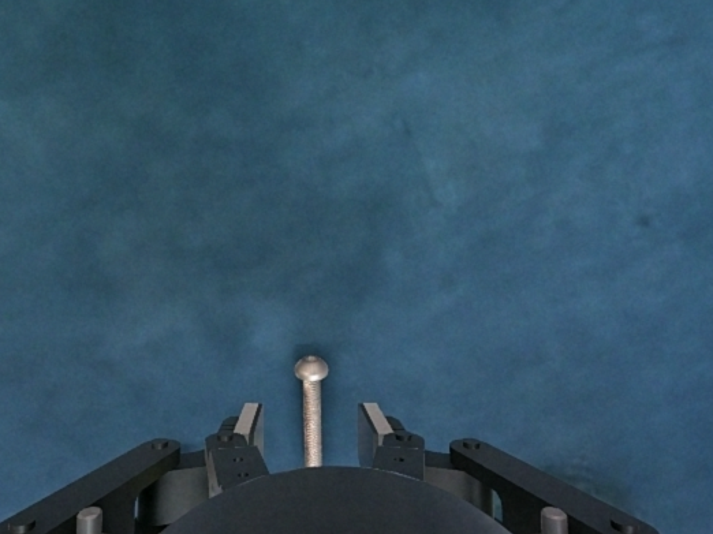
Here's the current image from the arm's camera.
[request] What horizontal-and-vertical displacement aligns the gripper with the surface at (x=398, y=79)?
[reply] right: 1.5 inches, up: 5.6 inches
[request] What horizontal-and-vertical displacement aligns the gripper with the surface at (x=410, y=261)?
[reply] right: 1.8 inches, up: 2.5 inches
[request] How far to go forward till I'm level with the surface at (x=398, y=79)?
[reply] 0.8 inches
